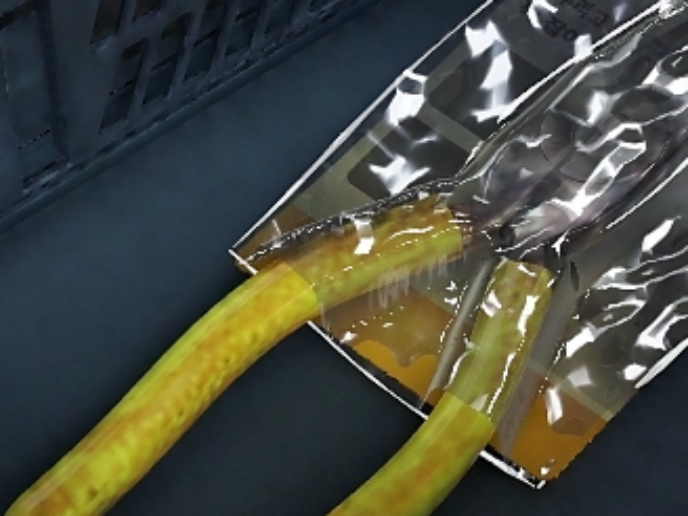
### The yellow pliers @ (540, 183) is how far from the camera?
Approx. 620 mm

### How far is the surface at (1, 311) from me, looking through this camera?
Approx. 628 mm

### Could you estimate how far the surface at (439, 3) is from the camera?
Approx. 661 mm

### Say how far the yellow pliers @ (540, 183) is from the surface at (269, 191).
Approx. 49 mm

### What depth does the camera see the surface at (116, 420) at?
Approx. 598 mm

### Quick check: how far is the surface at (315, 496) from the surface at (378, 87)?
Approx. 82 mm

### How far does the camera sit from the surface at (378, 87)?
Approx. 652 mm

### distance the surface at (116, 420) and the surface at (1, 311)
Approx. 40 mm

